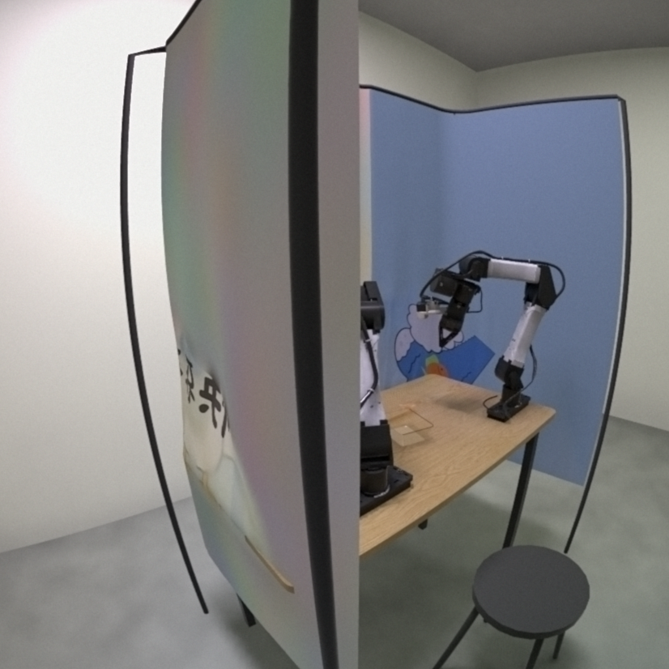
**Farther one, the spot at pixel <473, 567> or the clear rectangular slab at <411, 433>?**
My answer is the spot at pixel <473, 567>.

**I'm wondering how far the clear rectangular slab at <411, 433> is from the spot at pixel <206, 588>. Round it.**
Roughly 108cm in a straight line.

**distance from camera to the spot at pixel <178, 658>? Round it.**
Depth: 96cm.

**Give an estimate of the distance between the spot at pixel <178, 658> and the spot at pixel <292, 319>. Round it.**
Approximately 139cm.

**What's the z-distance of the spot at pixel <206, 588> from the camera? Round it.**
Roughly 131cm from the viewpoint.

**Can you tell me which is farther away, the spot at pixel <125, 181> or the spot at pixel <165, 608>?**
The spot at pixel <165, 608> is the farther one.

**What's the spatial distance between the spot at pixel <165, 608> and the spot at pixel <125, 181>? Round it.**
I get 146cm.

**Does the spot at pixel <292, 319> appear deeper in the image than the spot at pixel <521, 524>? Reply YES or NO.**
NO

